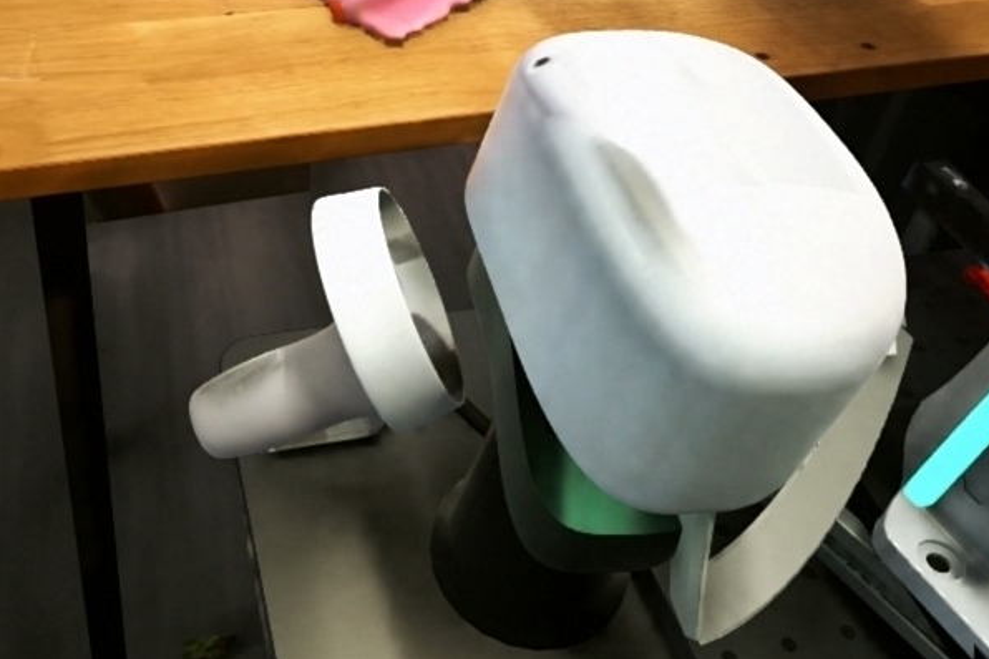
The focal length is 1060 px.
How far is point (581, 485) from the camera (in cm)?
34.6
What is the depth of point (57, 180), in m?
0.571
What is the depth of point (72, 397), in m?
0.739
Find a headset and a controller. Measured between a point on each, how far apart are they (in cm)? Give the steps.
Headset: at (679, 244), depth: about 28.6 cm
Controller: at (281, 389), depth: about 41.4 cm
Difference across the image: about 13.1 cm
Depth difference = 41.4 - 28.6 = 12.8 cm
Distance = sqrt(difference across the image^2 + depth difference^2) = sqrt(13.1^2 + 12.8^2) = 18.3 cm
